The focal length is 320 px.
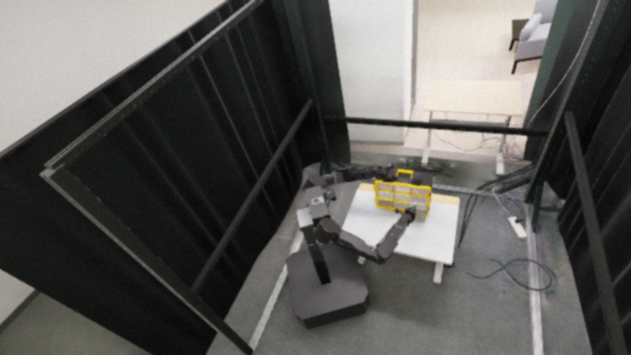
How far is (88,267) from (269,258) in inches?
66.99

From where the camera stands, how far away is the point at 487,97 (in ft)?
10.121

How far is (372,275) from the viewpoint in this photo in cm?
281.5

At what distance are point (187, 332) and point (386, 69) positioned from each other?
296.2 centimetres

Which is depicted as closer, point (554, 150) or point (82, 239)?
point (82, 239)

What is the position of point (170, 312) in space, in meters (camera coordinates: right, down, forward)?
(-0.983, 0.919, 2.157)

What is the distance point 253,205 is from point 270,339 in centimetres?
112.7

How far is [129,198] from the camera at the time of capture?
1.751 meters

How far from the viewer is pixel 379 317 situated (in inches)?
100.48

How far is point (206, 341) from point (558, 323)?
2663 millimetres

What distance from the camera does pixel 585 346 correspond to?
2166mm

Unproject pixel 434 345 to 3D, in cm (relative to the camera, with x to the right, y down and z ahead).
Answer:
(87.9, 123.9, 234.1)

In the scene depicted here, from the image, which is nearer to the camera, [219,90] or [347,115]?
[219,90]

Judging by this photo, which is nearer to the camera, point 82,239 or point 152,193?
point 82,239

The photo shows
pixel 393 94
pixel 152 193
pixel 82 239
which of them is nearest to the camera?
pixel 82 239

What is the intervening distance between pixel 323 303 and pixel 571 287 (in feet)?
6.248

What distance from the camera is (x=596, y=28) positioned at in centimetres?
187.6

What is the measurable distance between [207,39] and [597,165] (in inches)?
104.21

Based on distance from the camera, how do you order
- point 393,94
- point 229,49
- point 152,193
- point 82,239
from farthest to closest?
point 393,94 → point 229,49 → point 152,193 → point 82,239

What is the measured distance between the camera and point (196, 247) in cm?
232.4

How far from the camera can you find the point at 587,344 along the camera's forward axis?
7.121 ft

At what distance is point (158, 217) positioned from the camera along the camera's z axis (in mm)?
1943

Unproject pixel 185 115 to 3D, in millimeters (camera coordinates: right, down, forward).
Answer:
(-829, -398, 2027)
